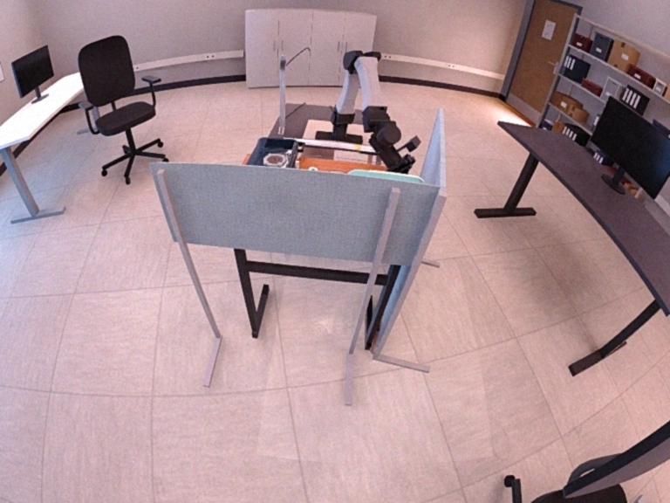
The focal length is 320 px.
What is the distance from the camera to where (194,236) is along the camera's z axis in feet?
3.037

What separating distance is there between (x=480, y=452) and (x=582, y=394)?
75.3 centimetres

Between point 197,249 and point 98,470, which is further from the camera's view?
point 197,249

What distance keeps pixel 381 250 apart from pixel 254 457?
930 mm

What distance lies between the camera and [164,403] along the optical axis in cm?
113.3

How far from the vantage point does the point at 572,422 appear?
1.161m

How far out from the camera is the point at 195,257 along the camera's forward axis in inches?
67.41

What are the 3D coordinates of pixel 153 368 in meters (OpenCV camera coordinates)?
(-0.824, 0.534, 1.233)

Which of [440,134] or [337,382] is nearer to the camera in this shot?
[440,134]

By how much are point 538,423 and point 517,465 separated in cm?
24.9

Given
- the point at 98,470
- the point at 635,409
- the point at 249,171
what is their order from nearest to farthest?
the point at 249,171 < the point at 98,470 < the point at 635,409

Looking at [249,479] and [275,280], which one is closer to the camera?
[249,479]

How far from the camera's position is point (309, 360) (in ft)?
4.488

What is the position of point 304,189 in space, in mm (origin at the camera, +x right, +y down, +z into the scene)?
(-77, -155, 785)

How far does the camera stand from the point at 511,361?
141.3 cm

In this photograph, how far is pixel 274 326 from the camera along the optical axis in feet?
4.825

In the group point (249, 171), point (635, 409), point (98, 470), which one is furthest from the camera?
point (635, 409)

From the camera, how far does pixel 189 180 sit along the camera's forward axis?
0.775 m

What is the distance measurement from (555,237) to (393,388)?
189.0 centimetres

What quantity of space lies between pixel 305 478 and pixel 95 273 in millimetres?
1595

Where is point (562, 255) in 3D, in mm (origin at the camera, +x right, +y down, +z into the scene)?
(1735, 30, 2025)

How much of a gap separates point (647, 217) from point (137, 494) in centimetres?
290.1

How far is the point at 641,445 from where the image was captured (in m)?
0.323
